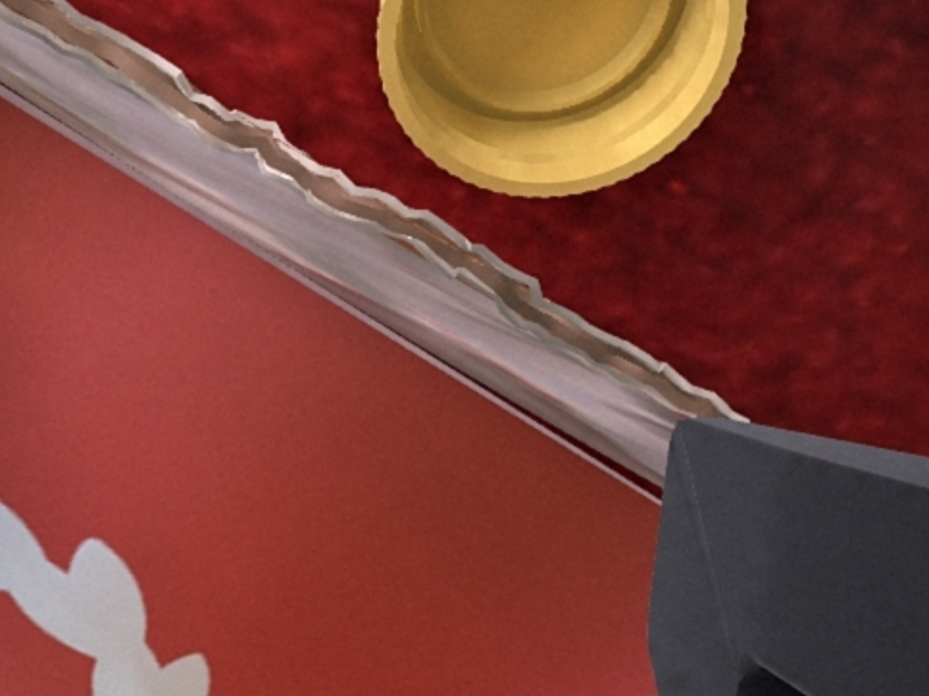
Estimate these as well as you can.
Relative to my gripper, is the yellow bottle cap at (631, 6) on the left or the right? The yellow bottle cap at (631, 6)? right.
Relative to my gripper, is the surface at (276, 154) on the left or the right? The surface at (276, 154)? right.
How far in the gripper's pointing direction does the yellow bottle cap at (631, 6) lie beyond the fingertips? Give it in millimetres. It's 71 millimetres.
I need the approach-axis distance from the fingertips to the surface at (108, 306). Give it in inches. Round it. I'd say 3 inches.
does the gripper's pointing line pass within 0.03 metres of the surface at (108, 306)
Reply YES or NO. YES
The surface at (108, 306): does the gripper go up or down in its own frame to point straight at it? It's down in the gripper's frame.
